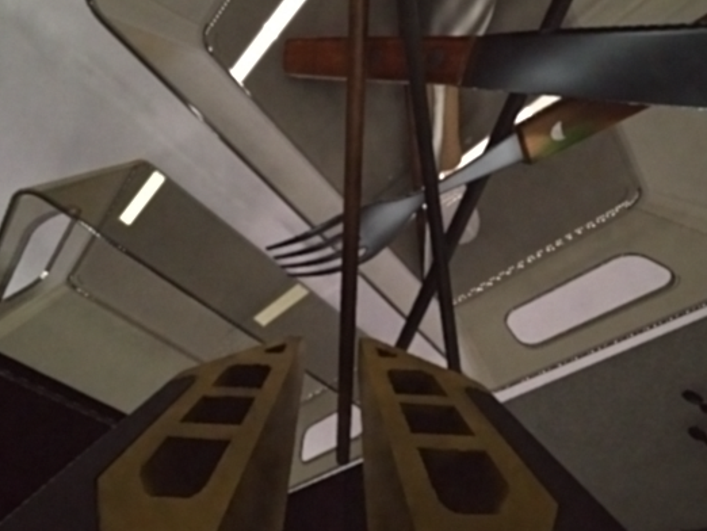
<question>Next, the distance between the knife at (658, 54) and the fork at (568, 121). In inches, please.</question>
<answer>Straight line: 0.8 inches.</answer>
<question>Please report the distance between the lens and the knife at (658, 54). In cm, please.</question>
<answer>Around 6.8 centimetres.</answer>
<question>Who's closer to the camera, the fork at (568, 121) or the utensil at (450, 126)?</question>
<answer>The closer one is the fork.</answer>
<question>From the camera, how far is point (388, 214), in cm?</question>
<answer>10.0 centimetres, roughly.</answer>
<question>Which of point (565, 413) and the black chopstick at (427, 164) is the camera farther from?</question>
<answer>Point (565, 413) is the farther one.</answer>
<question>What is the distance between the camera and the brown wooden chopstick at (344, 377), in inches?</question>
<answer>The depth is 3.6 inches.</answer>
